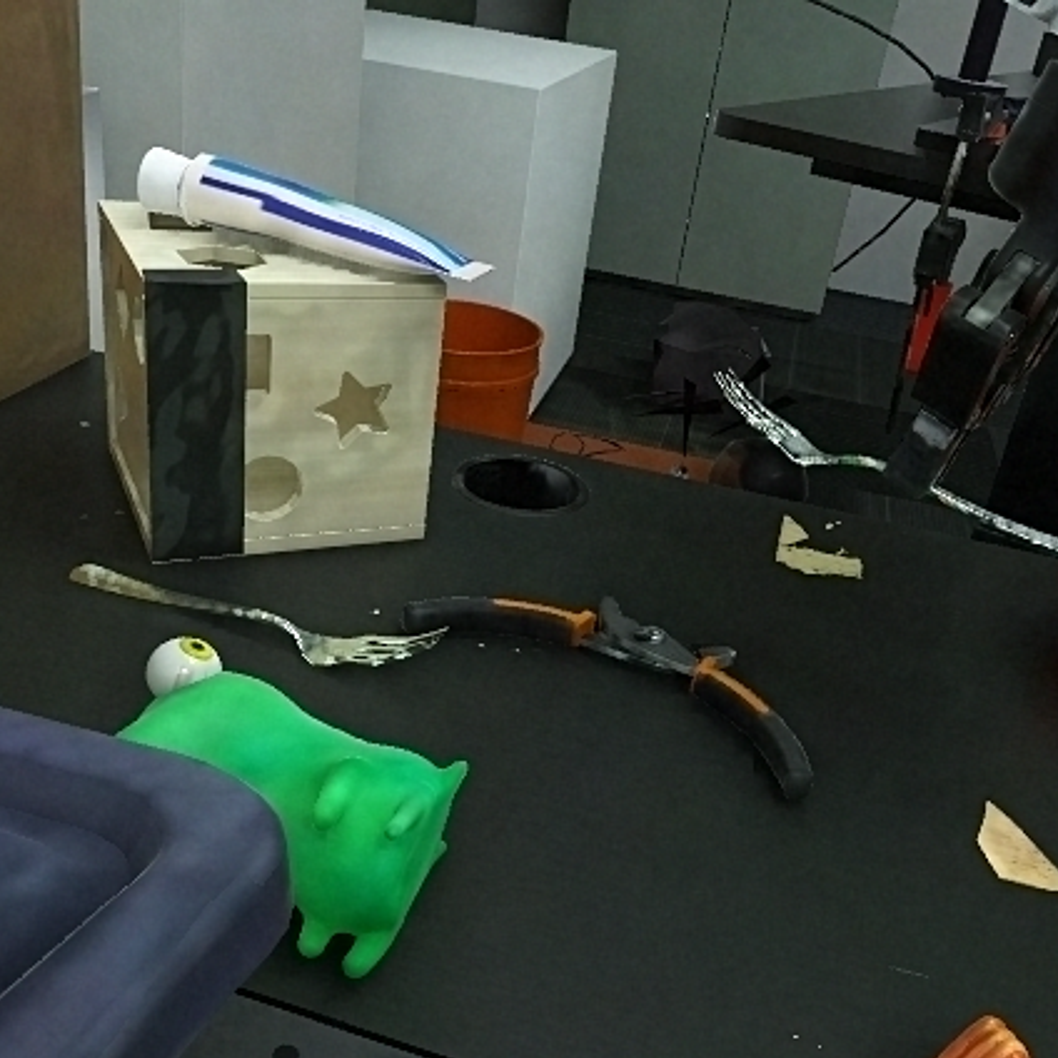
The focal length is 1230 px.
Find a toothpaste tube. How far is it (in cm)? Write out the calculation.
Location: (253, 198)
Opposite edges: (179, 185), (461, 255)
Size in the image = sqrt((461 - 179)^2 + (255 - 185)^2) = 291 px
Physical size ≈ 13.8 cm
Depth = focal length * physical size / size in the image = 1230 * 13.8 / 291 = 58.3 cm
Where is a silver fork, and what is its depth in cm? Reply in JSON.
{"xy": [789, 440], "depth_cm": 57.9}
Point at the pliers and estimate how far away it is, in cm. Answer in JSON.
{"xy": [527, 617], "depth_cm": 57.9}
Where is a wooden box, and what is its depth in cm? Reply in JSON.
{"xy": [205, 435], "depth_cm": 57.8}
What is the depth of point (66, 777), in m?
0.232
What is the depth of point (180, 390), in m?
0.562
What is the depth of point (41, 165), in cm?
72.0
